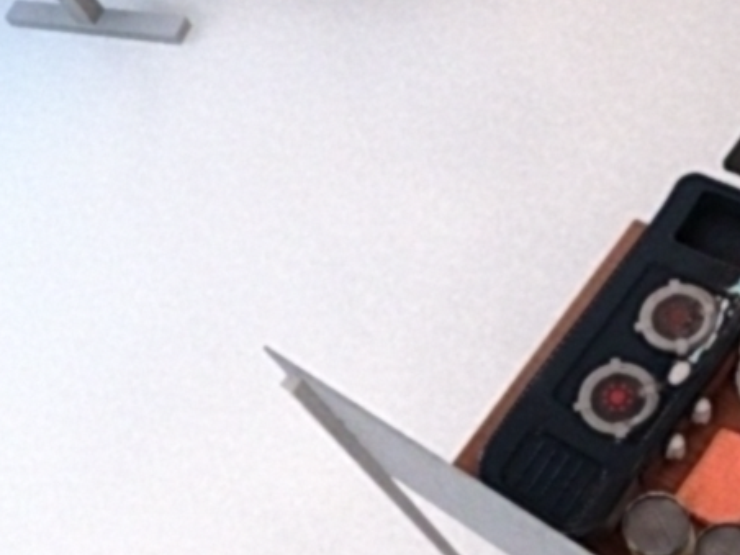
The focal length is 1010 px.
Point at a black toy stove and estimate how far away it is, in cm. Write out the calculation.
Location: (578, 460)
Opposite edges: (584, 308), (709, 397)
Apparent span = √((709 - 584)² + (397 - 308)²) = 153 px
True span ≈ 16.6 cm
Distance = focal length × true span / apparent span = 1010 × 16.6 / 153 = 109.6 cm
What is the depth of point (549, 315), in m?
2.020
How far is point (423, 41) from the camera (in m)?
2.439
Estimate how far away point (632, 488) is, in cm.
104.4
